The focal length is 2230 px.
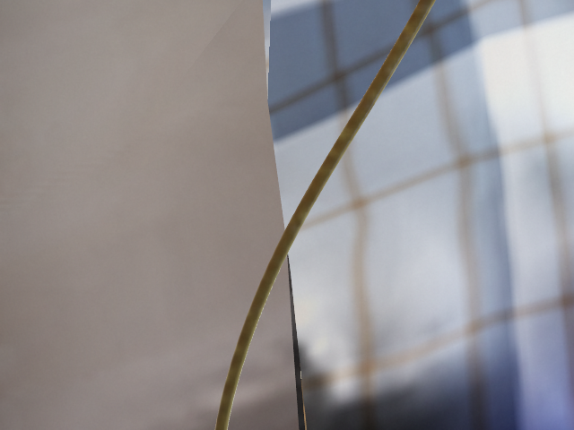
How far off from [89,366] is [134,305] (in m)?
0.062

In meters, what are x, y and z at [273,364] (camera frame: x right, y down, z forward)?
(-0.009, 0.109, 1.629)

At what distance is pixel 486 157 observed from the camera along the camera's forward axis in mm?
1538

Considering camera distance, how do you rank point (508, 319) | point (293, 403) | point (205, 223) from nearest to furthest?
point (508, 319)
point (293, 403)
point (205, 223)

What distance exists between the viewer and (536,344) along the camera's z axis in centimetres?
146.0

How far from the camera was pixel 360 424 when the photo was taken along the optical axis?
1.512 metres

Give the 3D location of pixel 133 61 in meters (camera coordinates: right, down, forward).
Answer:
(-0.129, -0.129, 1.863)

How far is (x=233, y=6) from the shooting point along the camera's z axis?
1807 millimetres

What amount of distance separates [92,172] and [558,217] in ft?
1.565

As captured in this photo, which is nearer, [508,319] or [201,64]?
[508,319]

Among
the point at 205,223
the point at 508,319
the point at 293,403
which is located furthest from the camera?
the point at 205,223

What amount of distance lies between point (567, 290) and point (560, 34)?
0.204 meters

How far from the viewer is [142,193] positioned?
1.786 meters

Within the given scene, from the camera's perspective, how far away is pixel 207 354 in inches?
66.00

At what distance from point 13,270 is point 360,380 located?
422mm

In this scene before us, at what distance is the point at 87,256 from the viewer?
5.889ft

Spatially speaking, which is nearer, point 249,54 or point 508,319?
point 508,319

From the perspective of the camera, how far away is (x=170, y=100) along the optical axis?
5.966 feet

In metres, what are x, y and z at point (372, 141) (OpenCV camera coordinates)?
(0.062, -0.053, 1.603)

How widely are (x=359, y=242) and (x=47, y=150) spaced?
408 millimetres

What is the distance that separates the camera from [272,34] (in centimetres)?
171.3

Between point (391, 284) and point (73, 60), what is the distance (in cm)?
47.2

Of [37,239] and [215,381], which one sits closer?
[215,381]
